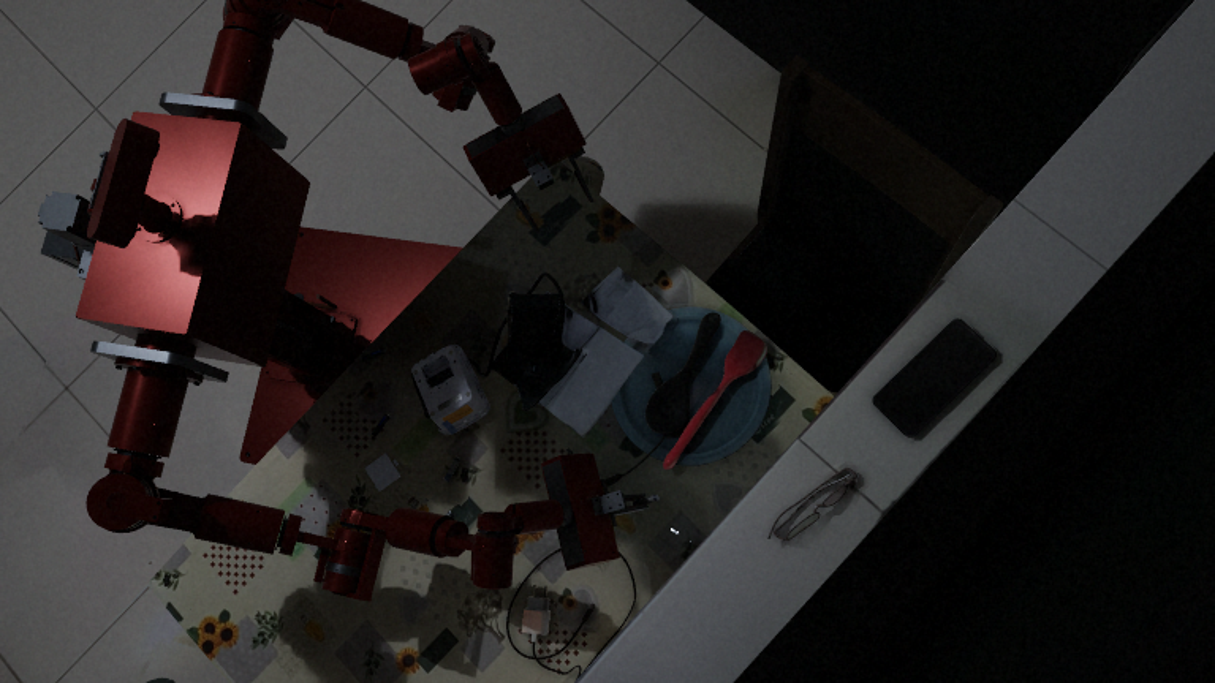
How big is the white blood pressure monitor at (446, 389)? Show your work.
True span ≈ 13.4 cm
Edges: (430, 355), (465, 426)
Span in pixels = √((465 − 430)² + (426 − 355)²) = 79 px
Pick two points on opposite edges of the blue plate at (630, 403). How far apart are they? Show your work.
True span ≈ 16.6 cm
Edges: (626, 339), (707, 398)
Span in pixels = √((707 − 626)² + (398 − 339)²) = 100 px
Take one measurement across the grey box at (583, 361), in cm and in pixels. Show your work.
True span ≈ 15.8 cm
Edges: (550, 412), (604, 330)
Span in pixels = √((604 − 550)² + (412 − 330)²) = 98 px
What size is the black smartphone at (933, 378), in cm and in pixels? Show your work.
True span ≈ 16.9 cm
Edges: (890, 420), (978, 335)
Span in pixels = √((978 − 890)² + (420 − 335)²) = 122 px
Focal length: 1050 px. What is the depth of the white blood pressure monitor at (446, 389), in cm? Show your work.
Depth = focal length × true span / span in pixels = 1050 × 13.4 / 79 = 178.1 cm
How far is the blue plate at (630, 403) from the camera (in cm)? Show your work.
Depth = focal length × true span / span in pixels = 1050 × 16.6 / 100 = 174.3 cm
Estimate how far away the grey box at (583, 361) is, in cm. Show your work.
Depth = focal length × true span / span in pixels = 1050 × 15.8 / 98 = 169.3 cm
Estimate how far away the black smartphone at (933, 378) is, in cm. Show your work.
Depth = focal length × true span / span in pixels = 1050 × 16.9 / 122 = 145.5 cm
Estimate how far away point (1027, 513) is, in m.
1.968
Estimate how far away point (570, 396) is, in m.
1.656
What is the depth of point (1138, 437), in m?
1.737
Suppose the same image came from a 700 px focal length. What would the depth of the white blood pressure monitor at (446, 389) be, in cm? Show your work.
Depth = focal length × true span / span in pixels = 700 × 13.4 / 79 = 118.7 cm
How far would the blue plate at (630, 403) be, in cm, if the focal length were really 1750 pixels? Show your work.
Depth = focal length × true span / span in pixels = 1750 × 16.6 / 100 = 290.5 cm
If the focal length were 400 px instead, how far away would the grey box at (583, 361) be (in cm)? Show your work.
Depth = focal length × true span / span in pixels = 400 × 15.8 / 98 = 64.5 cm
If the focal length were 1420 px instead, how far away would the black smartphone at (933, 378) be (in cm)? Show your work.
Depth = focal length × true span / span in pixels = 1420 × 16.9 / 122 = 196.7 cm
